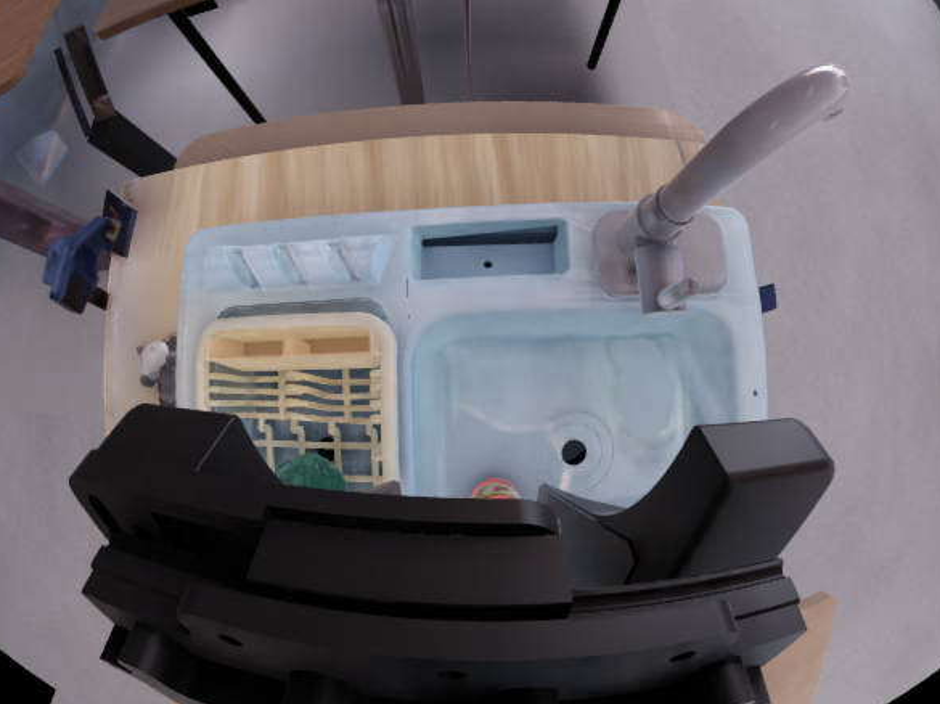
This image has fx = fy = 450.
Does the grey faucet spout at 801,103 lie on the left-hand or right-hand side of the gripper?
right
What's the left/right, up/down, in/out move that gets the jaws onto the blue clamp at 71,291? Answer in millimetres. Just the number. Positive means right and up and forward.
-353, +15, +151
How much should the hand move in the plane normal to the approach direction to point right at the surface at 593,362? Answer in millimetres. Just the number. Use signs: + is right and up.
+85, -46
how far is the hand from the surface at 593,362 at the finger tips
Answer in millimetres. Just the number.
182
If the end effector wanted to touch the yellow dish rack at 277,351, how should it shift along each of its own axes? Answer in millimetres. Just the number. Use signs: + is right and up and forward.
-136, -29, +137
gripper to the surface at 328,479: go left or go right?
left
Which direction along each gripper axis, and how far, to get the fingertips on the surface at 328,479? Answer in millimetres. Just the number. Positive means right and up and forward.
-91, -86, +76
